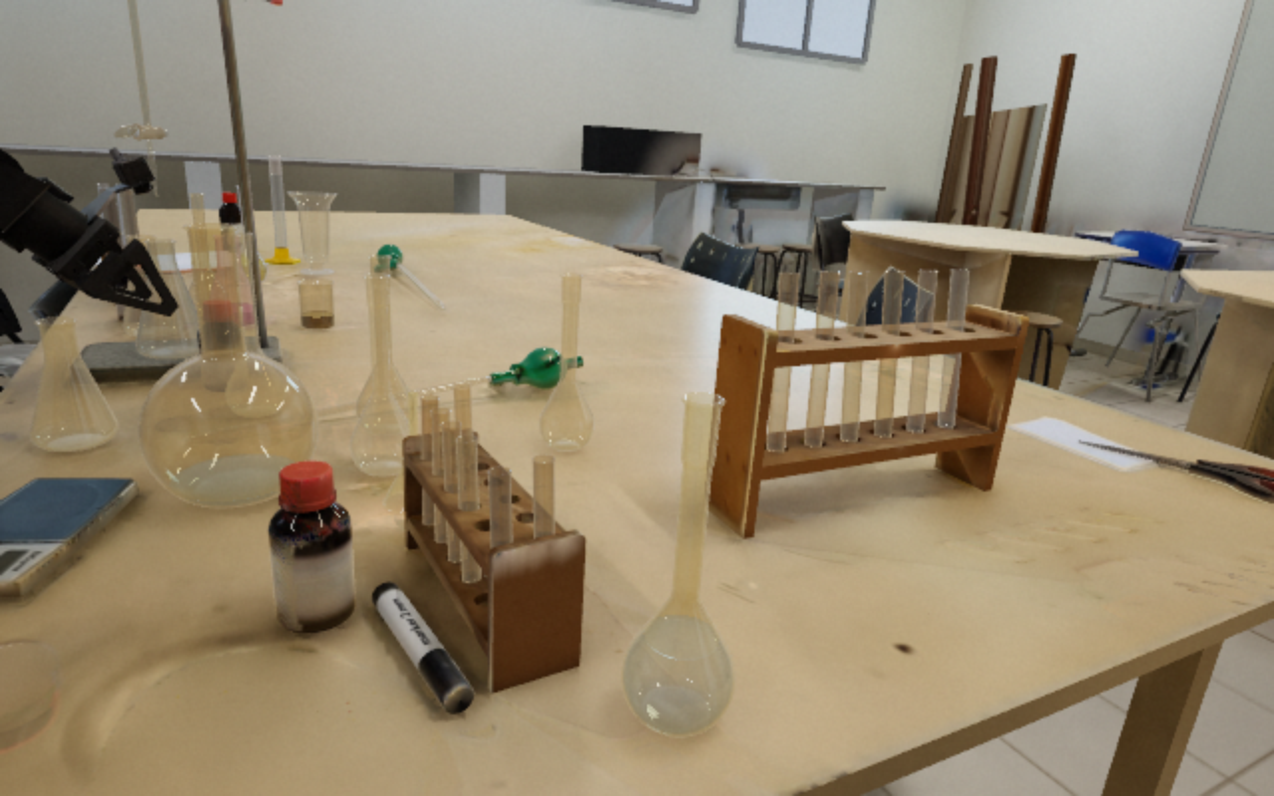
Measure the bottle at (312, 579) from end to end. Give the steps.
Actual size ~ 7.5 cm
Endpoints: (309, 511), (316, 632)
Apparent size = sqrt((316 - 309)**2 + (632 - 511)**2) = 121 px
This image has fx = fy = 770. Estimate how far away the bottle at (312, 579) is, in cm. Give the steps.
Distance = focal length * actual size / apparent size = 770 * 7.5 / 121 = 47.7 cm
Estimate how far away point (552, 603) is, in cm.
42.6
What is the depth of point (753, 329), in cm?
57.5
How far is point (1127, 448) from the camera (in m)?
0.867
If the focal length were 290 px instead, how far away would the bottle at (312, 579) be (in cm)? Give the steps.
Distance = focal length * actual size / apparent size = 290 * 7.5 / 121 = 18.0 cm
